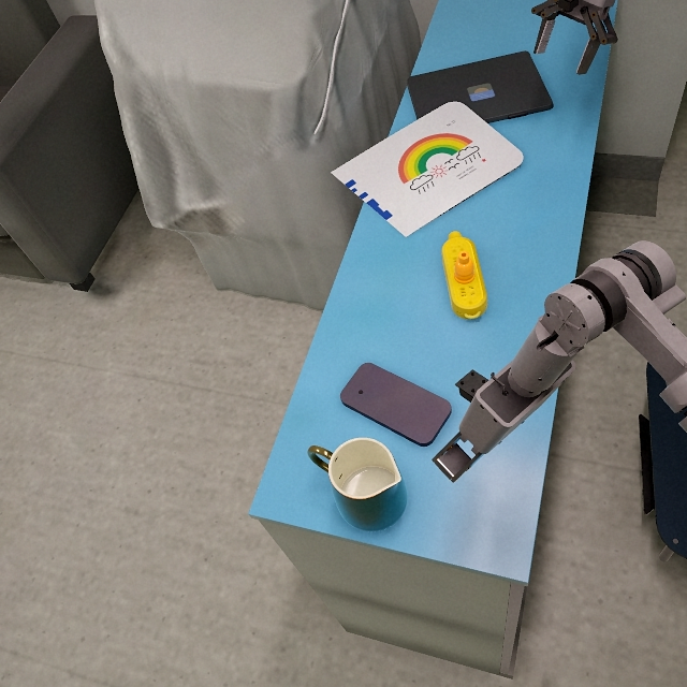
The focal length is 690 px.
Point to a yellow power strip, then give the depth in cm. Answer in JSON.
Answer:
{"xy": [466, 304], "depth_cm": 112.1}

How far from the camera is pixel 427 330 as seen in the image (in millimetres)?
1142

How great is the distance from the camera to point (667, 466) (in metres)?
1.554

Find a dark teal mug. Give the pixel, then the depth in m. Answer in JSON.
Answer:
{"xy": [384, 492], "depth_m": 0.886}

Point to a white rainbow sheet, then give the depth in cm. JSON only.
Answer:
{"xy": [391, 173], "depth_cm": 134.5}

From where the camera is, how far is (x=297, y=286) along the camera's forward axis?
7.249 feet

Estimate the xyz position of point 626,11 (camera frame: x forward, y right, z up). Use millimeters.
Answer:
(1908, 777, 913)

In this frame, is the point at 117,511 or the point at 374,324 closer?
the point at 374,324

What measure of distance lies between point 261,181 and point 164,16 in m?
0.444

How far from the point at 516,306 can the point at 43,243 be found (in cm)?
172.8

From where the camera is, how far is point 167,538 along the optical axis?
1933 mm

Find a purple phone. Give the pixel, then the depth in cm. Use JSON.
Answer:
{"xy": [378, 386], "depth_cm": 108.4}

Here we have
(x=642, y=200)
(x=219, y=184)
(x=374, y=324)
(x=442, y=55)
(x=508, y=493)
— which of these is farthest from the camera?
(x=642, y=200)

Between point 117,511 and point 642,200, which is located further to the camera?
point 642,200

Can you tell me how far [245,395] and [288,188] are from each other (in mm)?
677

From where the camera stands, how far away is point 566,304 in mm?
511

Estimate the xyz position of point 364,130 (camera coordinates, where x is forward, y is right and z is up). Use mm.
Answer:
(1815, 55, 557)

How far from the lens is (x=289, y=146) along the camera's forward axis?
1.691 m

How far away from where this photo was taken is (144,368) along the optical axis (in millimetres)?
2272

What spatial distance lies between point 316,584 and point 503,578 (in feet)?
1.696

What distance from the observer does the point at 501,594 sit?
999 mm
